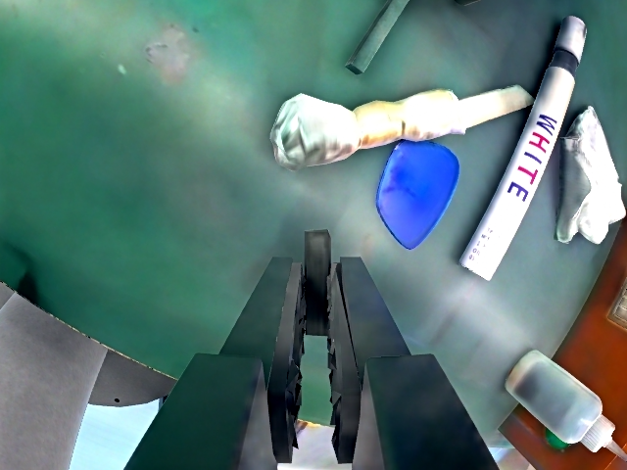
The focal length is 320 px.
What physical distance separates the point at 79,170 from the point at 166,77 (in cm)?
3.8

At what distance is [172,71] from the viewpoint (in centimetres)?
7.9

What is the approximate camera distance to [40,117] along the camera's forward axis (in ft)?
0.225

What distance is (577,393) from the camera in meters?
0.136

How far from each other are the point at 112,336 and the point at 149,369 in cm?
56.8

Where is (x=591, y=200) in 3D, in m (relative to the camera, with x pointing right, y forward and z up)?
(0.158, 0.136, 0.020)

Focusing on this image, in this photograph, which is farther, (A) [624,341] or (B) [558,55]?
(A) [624,341]

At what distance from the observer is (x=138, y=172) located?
8.5cm

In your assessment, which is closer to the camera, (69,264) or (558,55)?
(69,264)

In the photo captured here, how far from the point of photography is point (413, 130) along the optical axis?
0.098m

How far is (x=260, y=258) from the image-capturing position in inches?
4.12

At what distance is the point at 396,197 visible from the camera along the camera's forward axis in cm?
11.0

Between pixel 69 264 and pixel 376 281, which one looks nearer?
pixel 69 264

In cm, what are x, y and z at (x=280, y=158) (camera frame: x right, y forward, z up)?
(-0.9, 8.7, 2.1)

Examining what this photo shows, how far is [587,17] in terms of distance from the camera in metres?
0.118

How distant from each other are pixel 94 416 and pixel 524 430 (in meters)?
1.336

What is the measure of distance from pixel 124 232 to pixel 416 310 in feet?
0.386
